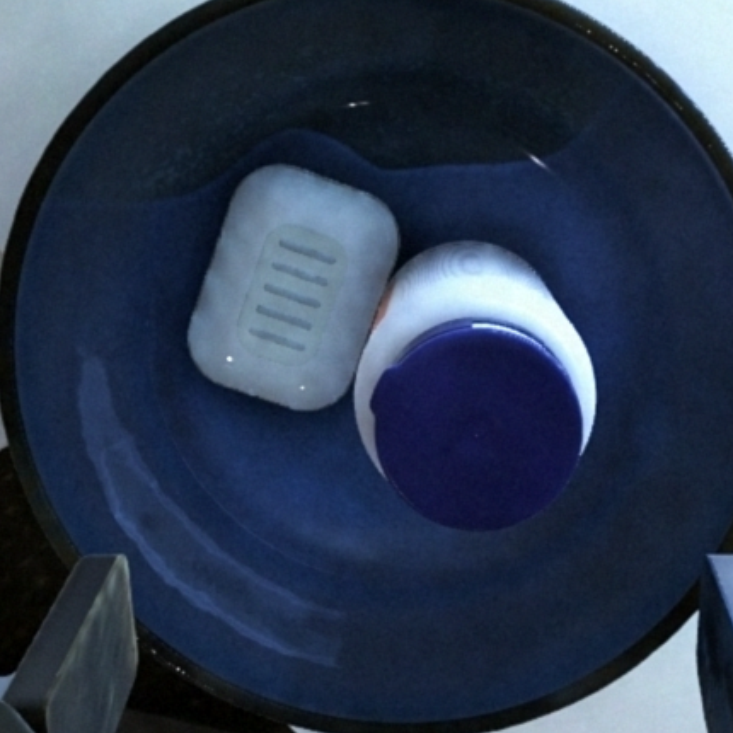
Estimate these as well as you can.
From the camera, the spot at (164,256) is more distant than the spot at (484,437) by 10.0 centimetres.
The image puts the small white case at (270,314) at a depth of 29.3 centimetres.
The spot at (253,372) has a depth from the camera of 29.8 centimetres.
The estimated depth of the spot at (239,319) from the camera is 29.4 centimetres.
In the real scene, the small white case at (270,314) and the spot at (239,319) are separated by 0.8 centimetres, point to point.
